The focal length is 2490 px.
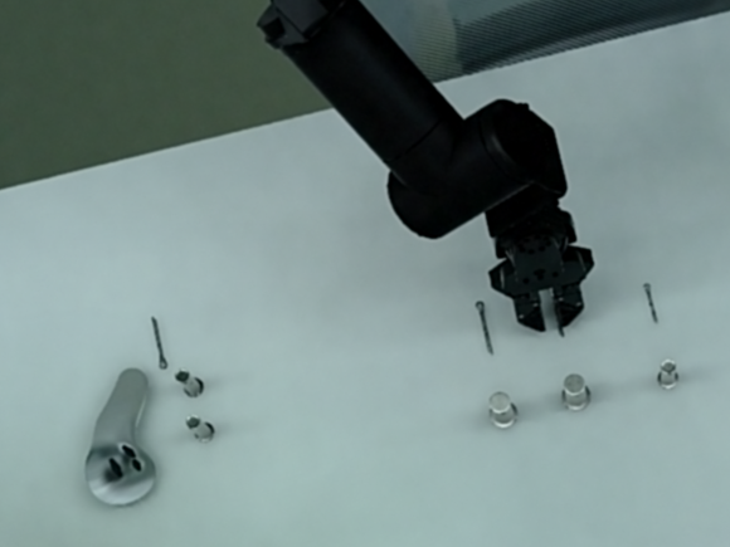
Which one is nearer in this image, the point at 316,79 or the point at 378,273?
the point at 316,79

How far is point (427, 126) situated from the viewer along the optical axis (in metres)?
2.036

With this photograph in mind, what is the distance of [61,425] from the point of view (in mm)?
2423

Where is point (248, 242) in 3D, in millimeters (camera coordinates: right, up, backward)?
(-114, 31, -2445)

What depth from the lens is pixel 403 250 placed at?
2.425m

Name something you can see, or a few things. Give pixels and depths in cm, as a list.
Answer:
- grey curved handle [120, 478]: 236.5 cm

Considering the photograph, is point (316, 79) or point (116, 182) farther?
point (116, 182)

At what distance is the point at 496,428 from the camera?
2.376 metres

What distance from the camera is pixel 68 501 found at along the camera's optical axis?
7.891 ft

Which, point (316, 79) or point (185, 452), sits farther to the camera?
point (185, 452)

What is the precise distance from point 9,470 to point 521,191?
0.626 meters

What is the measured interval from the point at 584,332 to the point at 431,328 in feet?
0.485

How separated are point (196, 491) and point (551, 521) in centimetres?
34.1

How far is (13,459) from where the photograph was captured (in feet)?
7.941

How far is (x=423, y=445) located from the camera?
238.0cm

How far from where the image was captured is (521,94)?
2448 mm

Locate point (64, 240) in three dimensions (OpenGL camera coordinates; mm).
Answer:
(-298, 32, -2465)

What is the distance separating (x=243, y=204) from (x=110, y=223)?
0.441 ft
